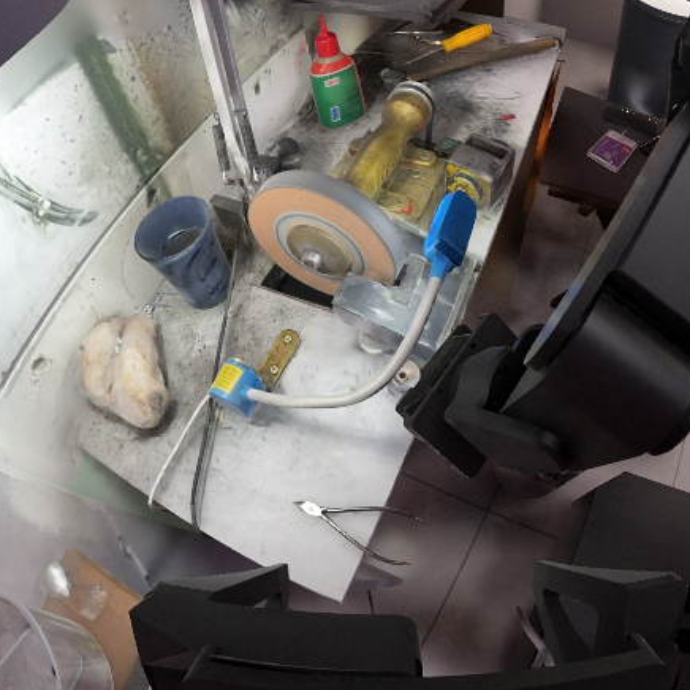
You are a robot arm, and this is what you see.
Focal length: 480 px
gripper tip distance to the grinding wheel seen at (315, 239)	293 mm
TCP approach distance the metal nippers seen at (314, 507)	197 mm
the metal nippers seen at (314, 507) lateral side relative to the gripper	left
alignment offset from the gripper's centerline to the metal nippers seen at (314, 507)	left 72 mm; down 46 mm
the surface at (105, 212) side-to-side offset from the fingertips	left 282 mm
